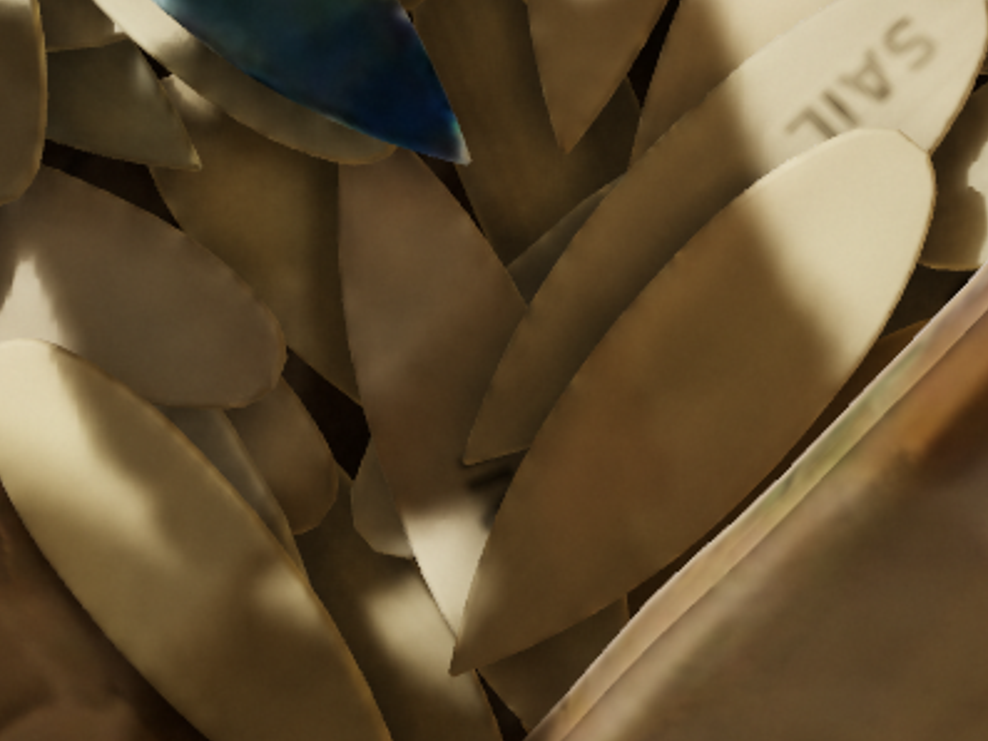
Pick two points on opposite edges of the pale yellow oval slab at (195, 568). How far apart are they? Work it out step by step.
True size ~ 3.3 cm
Edge pixels: (109, 638), (260, 518)
Apparent size = sqrt((260 - 109)**2 + (638 - 518)**2) = 193 px
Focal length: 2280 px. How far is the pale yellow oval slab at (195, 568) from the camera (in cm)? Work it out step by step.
Distance = focal length * true size / apparent size = 2280 * 3.3 / 193 = 39.0 cm
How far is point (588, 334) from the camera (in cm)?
35.8
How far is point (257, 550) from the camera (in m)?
0.368
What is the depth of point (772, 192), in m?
0.349
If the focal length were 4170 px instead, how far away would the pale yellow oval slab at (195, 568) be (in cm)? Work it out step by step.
Distance = focal length * true size / apparent size = 4170 * 3.3 / 193 = 71.3 cm
